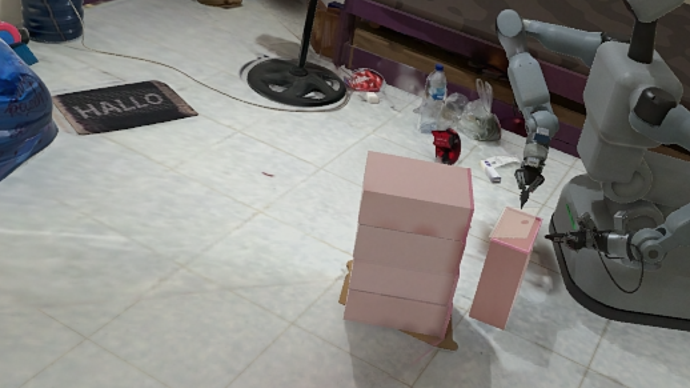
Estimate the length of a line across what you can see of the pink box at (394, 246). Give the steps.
Actual span ≈ 30.0 cm
Opposite edges: (354, 240), (462, 258)
Apparent span = √((462 − 354)² + (258 − 240)²) = 109 px
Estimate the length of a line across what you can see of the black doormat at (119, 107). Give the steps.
Actual span ≈ 47.0 cm
Opposite edges: (64, 116), (180, 98)
Apparent span = √((180 − 64)² + (116 − 98)²) = 117 px
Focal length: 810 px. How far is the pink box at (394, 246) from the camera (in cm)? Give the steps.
Distance = focal length × actual span ÷ apparent span = 810 × 30.0 ÷ 109 = 222.9 cm
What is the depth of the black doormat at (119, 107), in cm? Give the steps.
Distance = focal length × actual span ÷ apparent span = 810 × 47.0 ÷ 117 = 325.4 cm
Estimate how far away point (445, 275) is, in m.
2.278
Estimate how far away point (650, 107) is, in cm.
219.9
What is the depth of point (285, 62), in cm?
380.3
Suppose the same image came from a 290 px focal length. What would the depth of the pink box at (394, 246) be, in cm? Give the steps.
Distance = focal length × actual span ÷ apparent span = 290 × 30.0 ÷ 109 = 79.8 cm
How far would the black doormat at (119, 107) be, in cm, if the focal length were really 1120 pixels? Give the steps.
Distance = focal length × actual span ÷ apparent span = 1120 × 47.0 ÷ 117 = 449.9 cm
